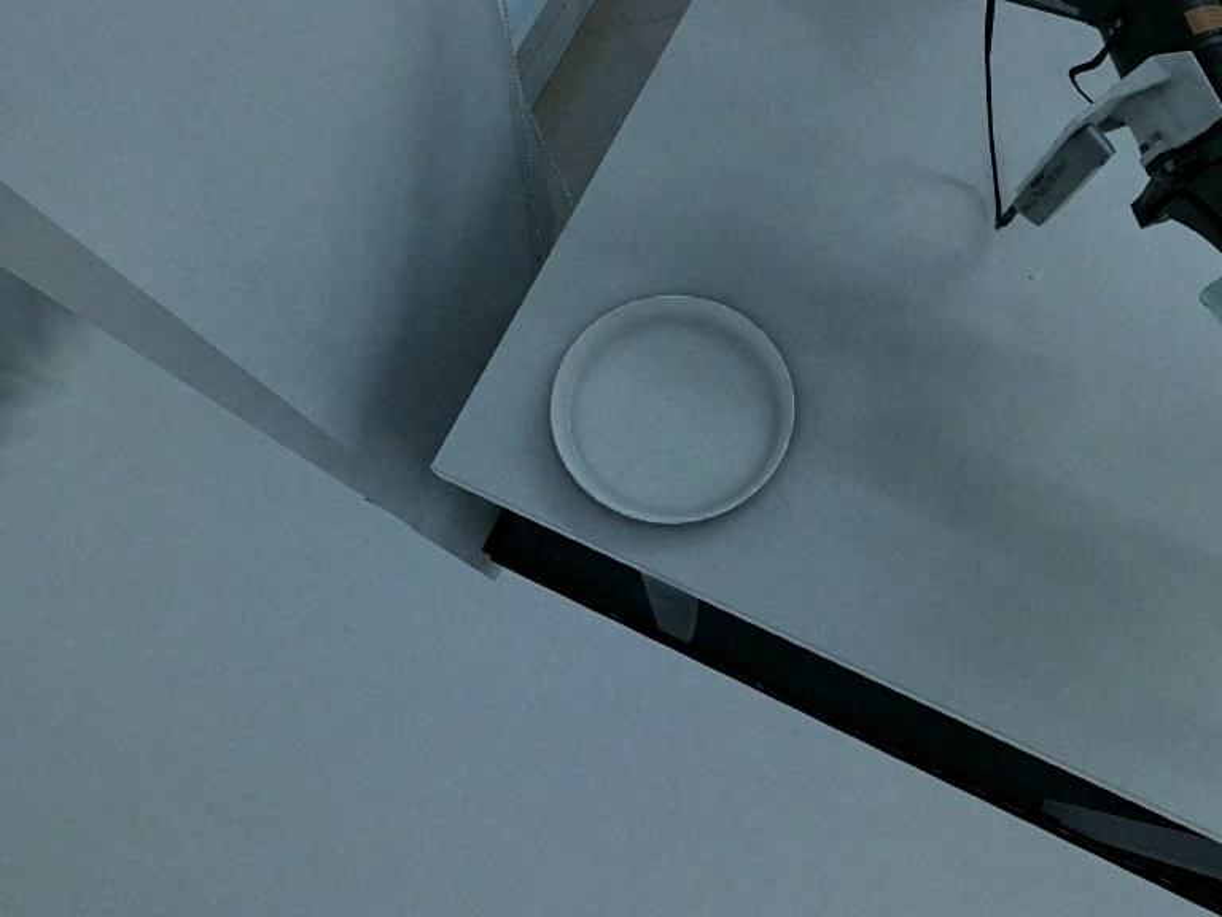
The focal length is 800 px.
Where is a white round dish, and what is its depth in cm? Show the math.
Pixel: (667, 435)
Edges: (550, 409), (793, 409)
Size in the image = 793 - 550 = 243 px
Actual size ≈ 18.6 cm
Distance from the camera = focal length * actual size / size in the image = 800 * 18.6 / 243 = 61.2 cm
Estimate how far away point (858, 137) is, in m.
0.69
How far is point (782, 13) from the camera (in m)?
0.74
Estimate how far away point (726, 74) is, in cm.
72.1
